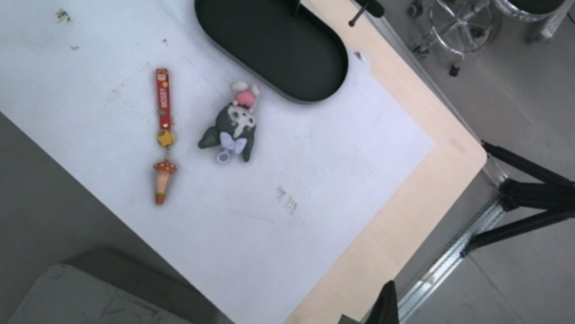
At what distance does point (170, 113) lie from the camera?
0.505 metres

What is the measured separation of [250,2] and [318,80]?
188 millimetres

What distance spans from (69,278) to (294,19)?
2.838ft

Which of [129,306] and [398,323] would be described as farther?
[129,306]

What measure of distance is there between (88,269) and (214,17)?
0.759m

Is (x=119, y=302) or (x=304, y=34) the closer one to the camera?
(x=304, y=34)

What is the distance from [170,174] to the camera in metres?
0.487

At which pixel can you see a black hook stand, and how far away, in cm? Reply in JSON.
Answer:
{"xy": [267, 25], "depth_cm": 53.5}

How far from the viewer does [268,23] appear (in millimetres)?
535

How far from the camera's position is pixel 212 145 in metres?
0.483

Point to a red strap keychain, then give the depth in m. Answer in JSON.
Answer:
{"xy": [164, 172], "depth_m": 0.480}

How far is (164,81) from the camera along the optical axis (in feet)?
1.627

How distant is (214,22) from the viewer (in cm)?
52.3

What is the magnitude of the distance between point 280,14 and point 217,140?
26.6cm

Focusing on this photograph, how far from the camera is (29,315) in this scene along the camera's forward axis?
31.99 inches

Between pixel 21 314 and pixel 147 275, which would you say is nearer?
pixel 21 314

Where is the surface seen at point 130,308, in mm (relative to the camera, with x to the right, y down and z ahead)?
(-420, 392, 842)

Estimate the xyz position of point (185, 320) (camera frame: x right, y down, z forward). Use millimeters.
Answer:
(-283, 438, 858)

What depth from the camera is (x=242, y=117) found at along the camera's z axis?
1.551ft
